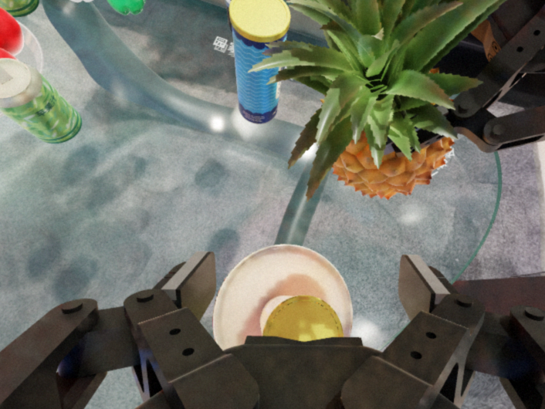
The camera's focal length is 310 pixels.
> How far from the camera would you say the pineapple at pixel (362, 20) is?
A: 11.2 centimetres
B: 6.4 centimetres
A: 11.2 centimetres
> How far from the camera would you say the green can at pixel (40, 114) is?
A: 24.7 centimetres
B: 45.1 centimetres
B: 45.1 centimetres
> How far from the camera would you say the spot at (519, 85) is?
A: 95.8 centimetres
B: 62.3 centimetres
A: 95.8 centimetres
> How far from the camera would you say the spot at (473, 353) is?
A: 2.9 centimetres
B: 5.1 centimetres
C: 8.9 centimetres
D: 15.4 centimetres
C: 8.9 centimetres
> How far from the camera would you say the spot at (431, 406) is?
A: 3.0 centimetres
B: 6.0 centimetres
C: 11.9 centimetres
B: 6.0 centimetres
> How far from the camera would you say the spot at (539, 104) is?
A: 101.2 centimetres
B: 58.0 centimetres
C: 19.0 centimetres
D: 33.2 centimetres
A: 101.2 centimetres
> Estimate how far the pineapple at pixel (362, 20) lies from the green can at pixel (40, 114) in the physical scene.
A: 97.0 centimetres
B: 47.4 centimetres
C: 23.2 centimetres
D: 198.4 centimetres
B: 47.4 centimetres
